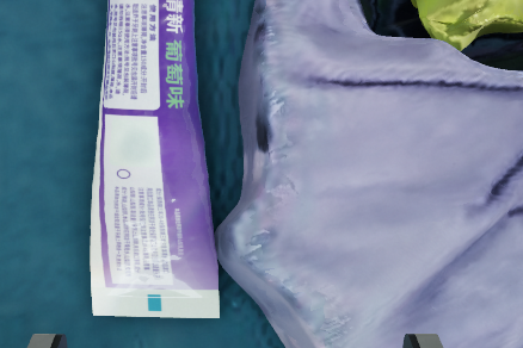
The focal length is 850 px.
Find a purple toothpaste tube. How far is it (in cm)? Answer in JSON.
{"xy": [157, 260], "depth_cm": 33.0}
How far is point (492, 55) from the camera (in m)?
0.31
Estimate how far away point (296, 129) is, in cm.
29.3
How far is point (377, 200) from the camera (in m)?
0.28
